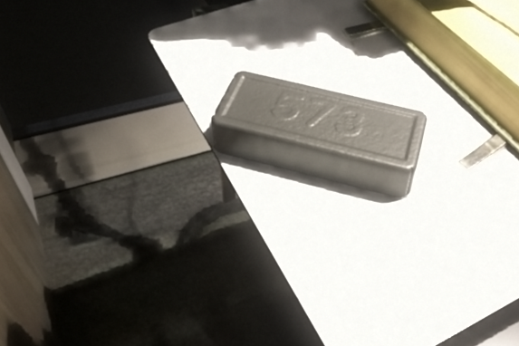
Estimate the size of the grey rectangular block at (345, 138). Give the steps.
True size ≈ 12.5 cm
Opposite edges: (215, 108), (419, 156)
Size in pixels = √((419 - 215)² + (156 - 108)²) = 210 px
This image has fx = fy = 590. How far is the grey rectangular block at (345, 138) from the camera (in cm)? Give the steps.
Depth = focal length · true size / size in pixels = 590 · 12.5 / 210 = 35.1 cm
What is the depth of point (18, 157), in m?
1.610
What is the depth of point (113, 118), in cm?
172.8
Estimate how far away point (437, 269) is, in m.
0.329
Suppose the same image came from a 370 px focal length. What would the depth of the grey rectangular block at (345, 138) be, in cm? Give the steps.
Depth = focal length · true size / size in pixels = 370 · 12.5 / 210 = 22.0 cm
